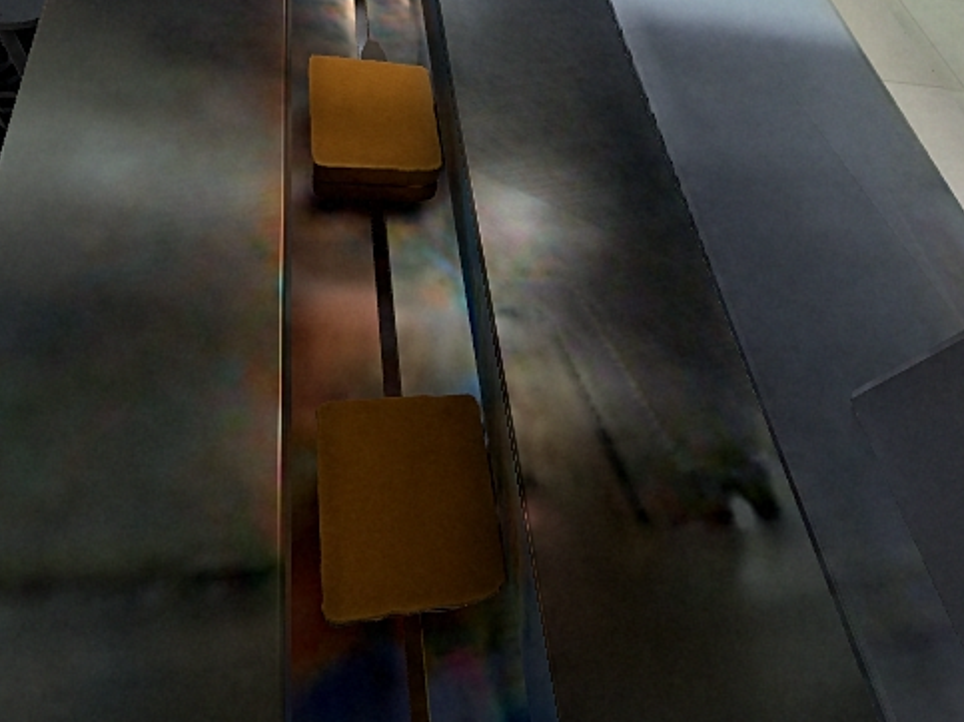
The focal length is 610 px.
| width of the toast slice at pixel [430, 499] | 6.8 cm |
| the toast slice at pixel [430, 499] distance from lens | 24.1 cm |
